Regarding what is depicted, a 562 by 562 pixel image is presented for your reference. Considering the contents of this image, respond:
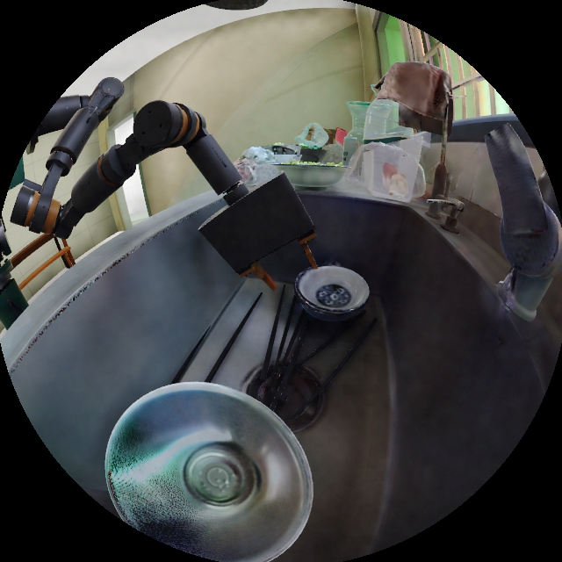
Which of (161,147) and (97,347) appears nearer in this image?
(97,347)

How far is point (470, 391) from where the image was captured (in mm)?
94

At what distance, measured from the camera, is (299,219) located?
25.6 centimetres

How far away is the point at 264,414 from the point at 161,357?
0.173 m

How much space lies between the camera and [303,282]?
371 mm

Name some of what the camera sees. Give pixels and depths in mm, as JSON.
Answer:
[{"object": "brown cloth", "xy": [414, 103], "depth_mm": 155}, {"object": "large basin", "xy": [165, 457], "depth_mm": 142}]

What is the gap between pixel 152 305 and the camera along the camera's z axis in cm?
21.7

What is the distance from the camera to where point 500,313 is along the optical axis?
8.4cm

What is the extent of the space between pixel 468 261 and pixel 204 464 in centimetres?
38.0

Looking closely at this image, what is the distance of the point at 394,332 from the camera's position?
306 mm

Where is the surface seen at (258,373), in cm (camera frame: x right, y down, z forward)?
(-3.5, 14.5, 28.5)

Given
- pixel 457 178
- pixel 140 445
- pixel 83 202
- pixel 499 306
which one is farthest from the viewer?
pixel 457 178

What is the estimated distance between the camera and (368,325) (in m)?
0.348

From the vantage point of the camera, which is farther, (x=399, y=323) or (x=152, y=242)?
(x=399, y=323)

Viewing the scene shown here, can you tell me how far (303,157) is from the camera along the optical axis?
0.696 meters

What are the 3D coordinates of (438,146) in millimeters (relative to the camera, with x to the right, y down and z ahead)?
(414, -354, 315)

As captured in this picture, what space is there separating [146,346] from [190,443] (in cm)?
13.9

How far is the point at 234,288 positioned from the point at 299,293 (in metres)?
0.180
